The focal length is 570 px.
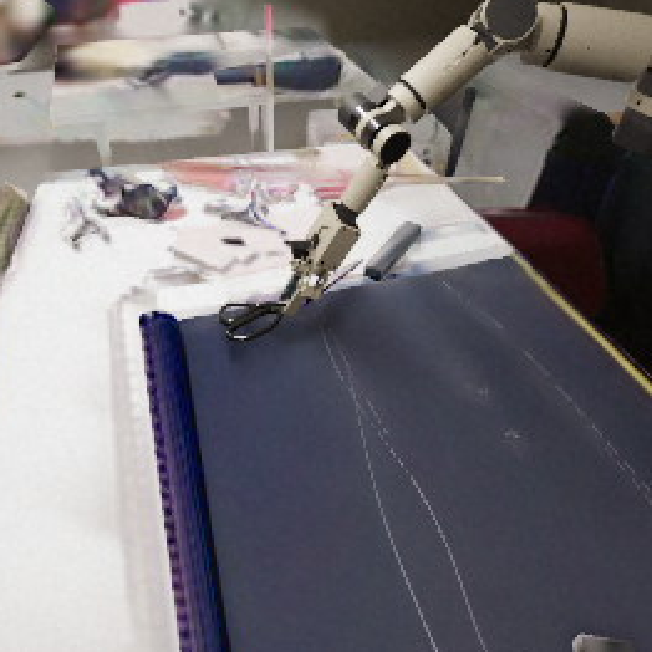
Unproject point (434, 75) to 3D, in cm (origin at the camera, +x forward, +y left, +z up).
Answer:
(79.4, -15.3, 36.0)

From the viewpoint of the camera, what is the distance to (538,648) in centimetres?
64.8

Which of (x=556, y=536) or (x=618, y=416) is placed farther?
(x=618, y=416)

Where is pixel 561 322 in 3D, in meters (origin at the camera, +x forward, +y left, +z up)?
(1.043, -0.418, 0.013)

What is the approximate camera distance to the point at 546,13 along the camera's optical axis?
826 mm

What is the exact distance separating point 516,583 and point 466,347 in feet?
1.286

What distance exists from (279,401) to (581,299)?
1.429 m

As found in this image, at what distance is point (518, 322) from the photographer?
3.406 ft

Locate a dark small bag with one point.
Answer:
[133, 205]

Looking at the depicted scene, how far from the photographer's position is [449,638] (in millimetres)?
649

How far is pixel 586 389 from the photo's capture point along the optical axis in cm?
92.6

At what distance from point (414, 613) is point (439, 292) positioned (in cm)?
58.8

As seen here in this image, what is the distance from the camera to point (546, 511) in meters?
0.767

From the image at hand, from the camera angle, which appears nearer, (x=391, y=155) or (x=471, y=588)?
(x=471, y=588)

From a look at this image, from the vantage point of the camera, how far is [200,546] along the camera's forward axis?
2.239 ft

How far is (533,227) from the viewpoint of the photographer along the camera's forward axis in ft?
6.514

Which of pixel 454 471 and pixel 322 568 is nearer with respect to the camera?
pixel 322 568

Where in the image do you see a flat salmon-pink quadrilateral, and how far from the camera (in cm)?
(240, 182), 137.6 cm

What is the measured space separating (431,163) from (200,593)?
1.745 metres
